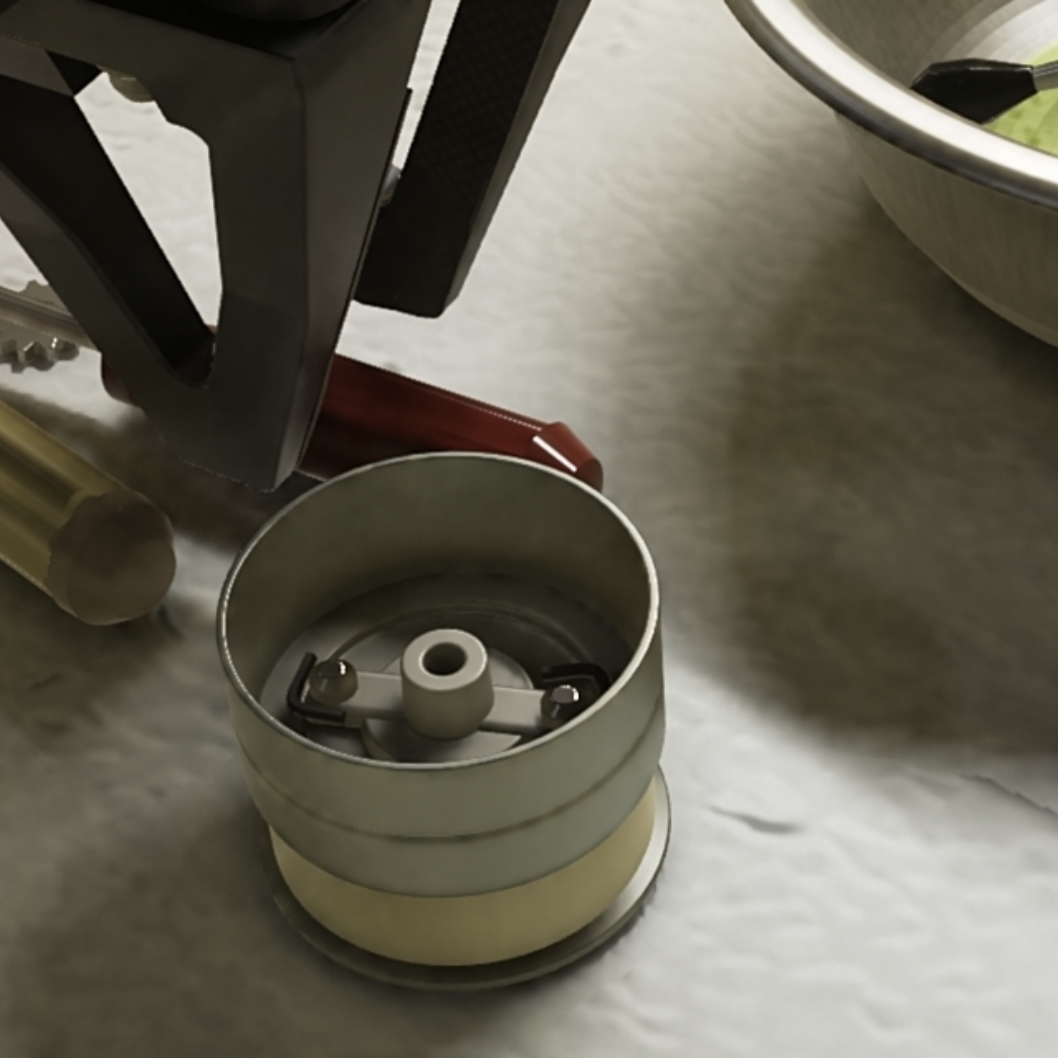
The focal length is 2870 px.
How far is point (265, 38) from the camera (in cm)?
22.6
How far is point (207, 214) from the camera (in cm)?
35.2
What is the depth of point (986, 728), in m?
0.282
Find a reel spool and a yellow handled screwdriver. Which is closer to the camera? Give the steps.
Reel spool: pixel (531, 719), depth ≈ 26.2 cm
Yellow handled screwdriver: pixel (25, 485), depth ≈ 29.9 cm
Compare the depths: 26.2 < 29.9
Closer: reel spool
